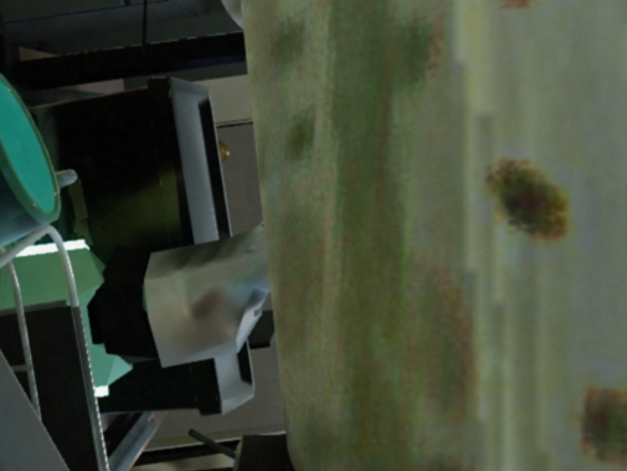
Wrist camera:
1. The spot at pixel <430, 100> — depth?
128 mm.
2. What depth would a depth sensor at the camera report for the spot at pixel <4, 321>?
Estimated at 804 mm.
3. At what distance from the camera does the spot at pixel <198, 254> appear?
The spot at pixel <198, 254> sits about 1260 mm away.
